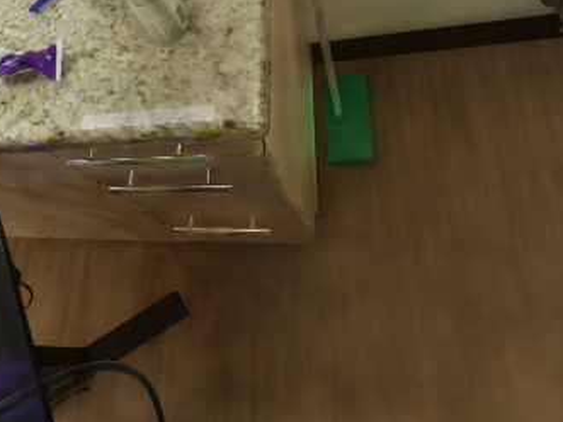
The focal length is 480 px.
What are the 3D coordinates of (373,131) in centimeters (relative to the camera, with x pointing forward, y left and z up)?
(134.3, -22.0, 22.2)

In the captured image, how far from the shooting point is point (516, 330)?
120.3cm

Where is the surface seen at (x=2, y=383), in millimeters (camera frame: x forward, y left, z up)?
(580, 342, -206)

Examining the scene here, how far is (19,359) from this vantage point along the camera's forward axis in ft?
1.91

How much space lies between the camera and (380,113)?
1352 millimetres

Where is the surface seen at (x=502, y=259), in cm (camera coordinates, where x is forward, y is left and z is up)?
(123.6, -44.4, -7.7)

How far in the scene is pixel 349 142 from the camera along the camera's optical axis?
4.334 ft

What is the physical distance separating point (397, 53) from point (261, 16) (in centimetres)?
94.7

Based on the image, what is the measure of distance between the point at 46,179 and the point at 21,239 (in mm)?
785

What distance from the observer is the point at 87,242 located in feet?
4.55

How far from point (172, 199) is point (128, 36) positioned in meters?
0.39

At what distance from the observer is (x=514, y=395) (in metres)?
1.18

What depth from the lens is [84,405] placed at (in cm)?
128.2

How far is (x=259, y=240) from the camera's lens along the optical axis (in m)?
1.20

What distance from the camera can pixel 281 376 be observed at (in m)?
1.24

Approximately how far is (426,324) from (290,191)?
53.4 centimetres
